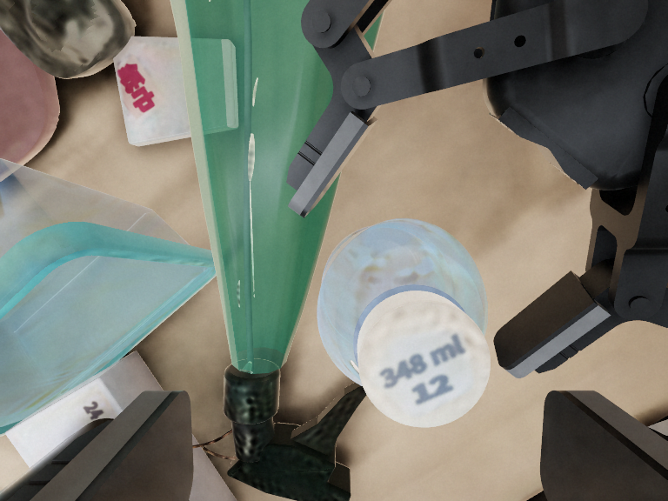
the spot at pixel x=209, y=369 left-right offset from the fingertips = left: 0.08 meters
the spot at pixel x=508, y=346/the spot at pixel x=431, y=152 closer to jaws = the spot at pixel x=508, y=346
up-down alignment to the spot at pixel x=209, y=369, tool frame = down: 0.05 meters
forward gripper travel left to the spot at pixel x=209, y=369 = 0.15 meters
